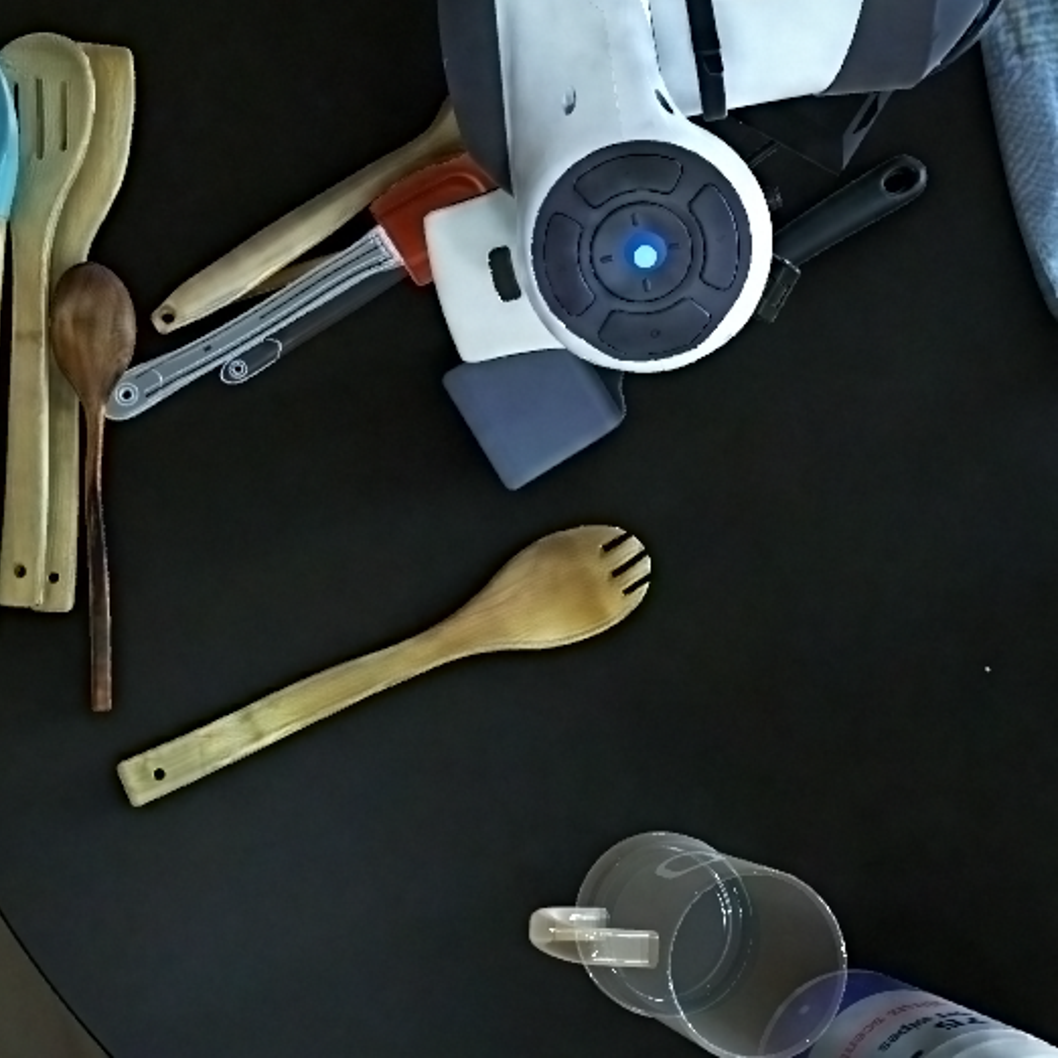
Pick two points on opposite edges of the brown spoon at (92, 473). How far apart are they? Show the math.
Real span ≈ 22.6 cm
Edge pixels: (92, 261), (92, 704)
Span in pixels = 704 - 261 = 443 px
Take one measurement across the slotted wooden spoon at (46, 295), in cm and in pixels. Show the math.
Real span ≈ 25.1 cm
Edge pixels: (45, 32), (47, 506)
Span in pixels = sqrt((47 - 45)^2 + (506 - 32)^2) = 474 px
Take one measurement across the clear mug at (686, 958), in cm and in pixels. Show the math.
Real span ≈ 8.7 cm
Edge pixels: (655, 1019), (738, 859)
Span in pixels = sqrt((738 - 655)^2 + (1019 - 859)^2) = 180 px
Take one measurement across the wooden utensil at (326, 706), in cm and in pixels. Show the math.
Real span ≈ 29.8 cm
Edge pixels: (132, 804), (644, 548)
Span in pixels = sqrt((644 - 132)^2 + (804 - 548)^2) = 572 px
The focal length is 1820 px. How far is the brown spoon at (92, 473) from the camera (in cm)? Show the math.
Depth = focal length * real span / span in pixels = 1820 * 22.6 / 443 = 92.8 cm
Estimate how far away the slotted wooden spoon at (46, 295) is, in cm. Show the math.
Depth = focal length * real span / span in pixels = 1820 * 25.1 / 474 = 96.4 cm
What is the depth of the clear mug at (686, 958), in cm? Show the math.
Depth = focal length * real span / span in pixels = 1820 * 8.7 / 180 = 88.0 cm
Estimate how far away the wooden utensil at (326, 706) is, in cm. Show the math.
Depth = focal length * real span / span in pixels = 1820 * 29.8 / 572 = 94.8 cm
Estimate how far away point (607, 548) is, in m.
0.979
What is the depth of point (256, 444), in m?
0.957
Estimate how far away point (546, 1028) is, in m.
0.937
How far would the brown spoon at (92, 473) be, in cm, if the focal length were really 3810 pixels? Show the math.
Depth = focal length * real span / span in pixels = 3810 * 22.6 / 443 = 194.4 cm
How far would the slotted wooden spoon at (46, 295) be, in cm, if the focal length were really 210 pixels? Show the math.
Depth = focal length * real span / span in pixels = 210 * 25.1 / 474 = 11.1 cm
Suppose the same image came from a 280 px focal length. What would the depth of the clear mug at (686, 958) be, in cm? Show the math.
Depth = focal length * real span / span in pixels = 280 * 8.7 / 180 = 13.5 cm
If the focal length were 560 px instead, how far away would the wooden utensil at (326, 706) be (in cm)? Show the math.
Depth = focal length * real span / span in pixels = 560 * 29.8 / 572 = 29.2 cm
